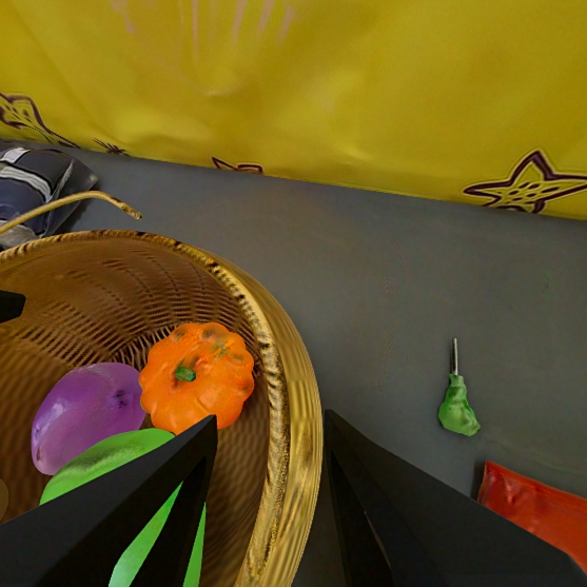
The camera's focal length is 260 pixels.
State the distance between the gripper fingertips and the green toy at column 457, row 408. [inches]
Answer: Roughly 6.8 inches.
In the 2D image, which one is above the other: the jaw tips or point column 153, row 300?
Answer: Point column 153, row 300.
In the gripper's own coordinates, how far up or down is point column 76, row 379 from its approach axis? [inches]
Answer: 0.9 inches down.
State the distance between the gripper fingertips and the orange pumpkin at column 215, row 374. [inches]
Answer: Roughly 3.2 inches.
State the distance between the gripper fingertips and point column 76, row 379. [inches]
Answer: Roughly 6.5 inches.
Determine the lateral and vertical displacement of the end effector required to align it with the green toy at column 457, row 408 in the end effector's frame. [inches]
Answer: 5.5 inches right, then 2.1 inches down.
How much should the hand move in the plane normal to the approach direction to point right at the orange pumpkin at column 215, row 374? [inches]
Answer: 1.6 inches left, then 0.6 inches down.
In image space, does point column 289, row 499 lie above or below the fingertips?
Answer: Below.
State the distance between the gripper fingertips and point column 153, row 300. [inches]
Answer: Roughly 7.3 inches.
